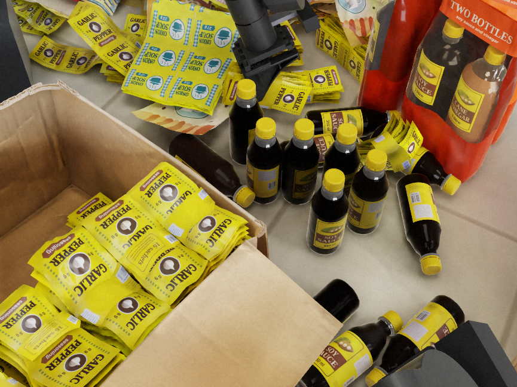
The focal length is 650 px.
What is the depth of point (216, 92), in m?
1.180
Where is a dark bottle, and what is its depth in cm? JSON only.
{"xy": [267, 153], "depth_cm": 101.4}
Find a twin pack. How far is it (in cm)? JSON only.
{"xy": [457, 69], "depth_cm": 100.7}
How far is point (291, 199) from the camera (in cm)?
110.0
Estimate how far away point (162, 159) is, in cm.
87.1
